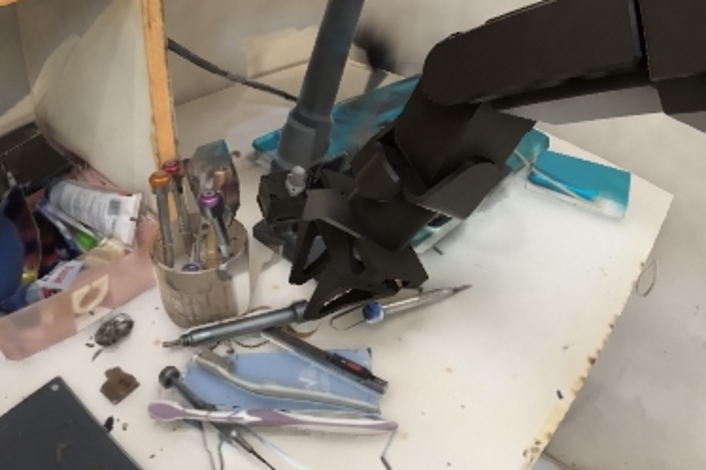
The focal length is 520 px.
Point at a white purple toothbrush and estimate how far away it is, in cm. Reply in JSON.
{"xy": [361, 427], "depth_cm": 37.5}
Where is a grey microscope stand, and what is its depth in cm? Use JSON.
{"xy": [301, 151], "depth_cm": 43.7}
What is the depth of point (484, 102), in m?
0.277
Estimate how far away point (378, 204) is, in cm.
35.4
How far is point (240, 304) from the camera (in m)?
0.452
